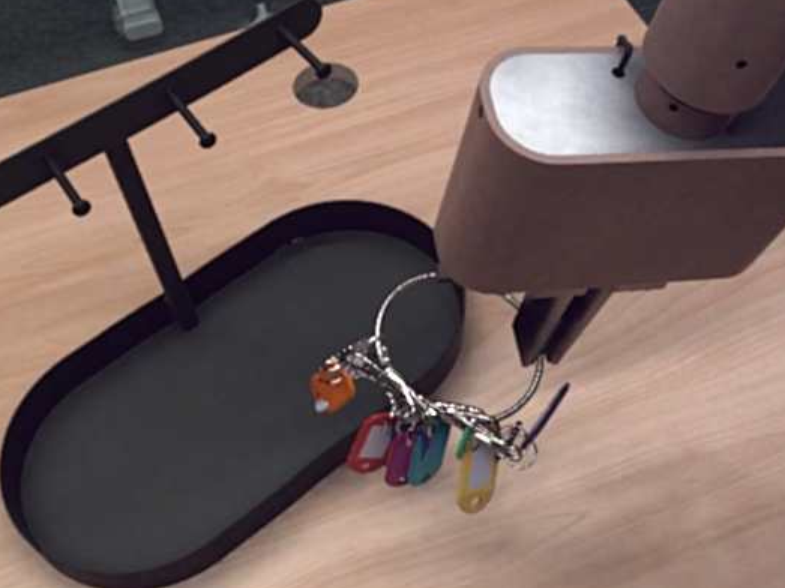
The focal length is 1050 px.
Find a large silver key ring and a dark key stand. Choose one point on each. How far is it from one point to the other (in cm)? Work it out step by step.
Large silver key ring: at (481, 459), depth: about 51.8 cm
Dark key stand: at (138, 464), depth: about 60.8 cm
Gap in the image plane: about 19.3 cm
Depth gap = 60.8 - 51.8 = 9.0 cm
Distance = sqrt(gap in the image plane^2 + depth gap^2) = sqrt(19.3^2 + 9.0^2) = 21.3 cm
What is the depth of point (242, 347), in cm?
65.3
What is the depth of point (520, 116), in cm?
36.5
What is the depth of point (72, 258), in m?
0.702
